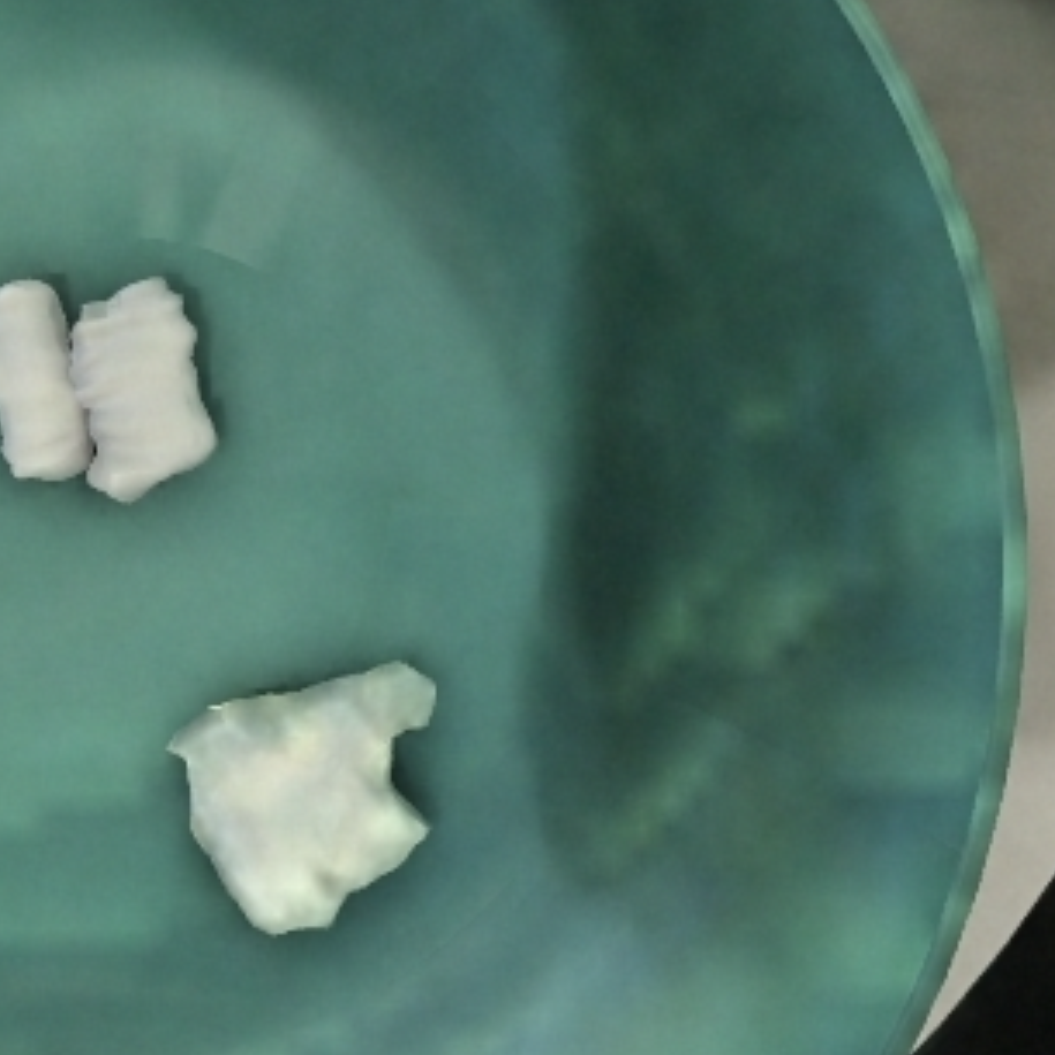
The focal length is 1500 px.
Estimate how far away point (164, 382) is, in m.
0.183
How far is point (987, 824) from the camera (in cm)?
12.0
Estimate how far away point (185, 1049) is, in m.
0.171
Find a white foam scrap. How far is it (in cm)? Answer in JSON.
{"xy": [344, 824], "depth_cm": 17.3}
